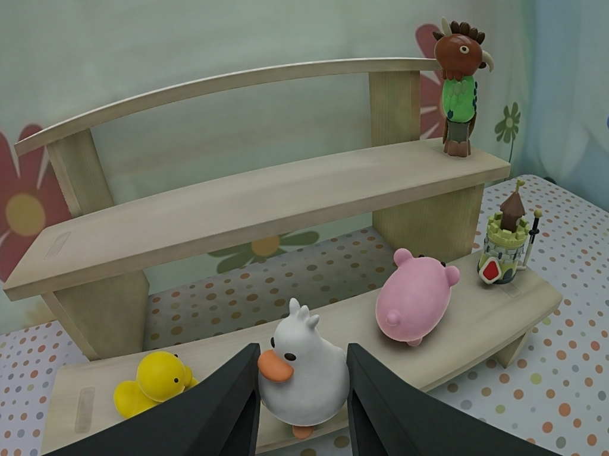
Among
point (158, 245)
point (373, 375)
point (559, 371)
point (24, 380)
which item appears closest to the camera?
point (373, 375)

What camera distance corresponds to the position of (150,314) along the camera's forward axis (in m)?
0.24

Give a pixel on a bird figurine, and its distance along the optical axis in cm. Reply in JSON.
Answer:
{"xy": [461, 51], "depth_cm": 13.9}

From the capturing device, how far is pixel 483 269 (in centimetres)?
15.6

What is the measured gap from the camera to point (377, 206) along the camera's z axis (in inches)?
5.70

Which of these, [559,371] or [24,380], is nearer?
[559,371]

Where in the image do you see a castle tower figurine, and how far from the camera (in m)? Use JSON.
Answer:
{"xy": [504, 229], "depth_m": 0.150}

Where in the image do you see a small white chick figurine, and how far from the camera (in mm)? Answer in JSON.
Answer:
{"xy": [299, 388], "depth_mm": 72}

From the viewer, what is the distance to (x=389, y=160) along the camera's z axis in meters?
0.18

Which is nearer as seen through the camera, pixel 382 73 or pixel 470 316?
pixel 470 316

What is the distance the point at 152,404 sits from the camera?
0.10 metres

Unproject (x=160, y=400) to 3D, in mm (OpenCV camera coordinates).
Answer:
(-53, 64, 94)

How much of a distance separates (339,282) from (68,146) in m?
0.23

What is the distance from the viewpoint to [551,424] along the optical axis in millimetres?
117

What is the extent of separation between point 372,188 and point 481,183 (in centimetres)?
7.2

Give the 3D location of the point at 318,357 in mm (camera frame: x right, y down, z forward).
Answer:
(3, 32, 73)

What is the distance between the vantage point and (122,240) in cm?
13.0

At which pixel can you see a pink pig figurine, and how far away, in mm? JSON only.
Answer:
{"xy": [418, 297], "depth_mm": 120}

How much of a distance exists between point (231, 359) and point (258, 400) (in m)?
0.02

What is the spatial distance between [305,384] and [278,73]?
158mm

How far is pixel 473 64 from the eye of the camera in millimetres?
142
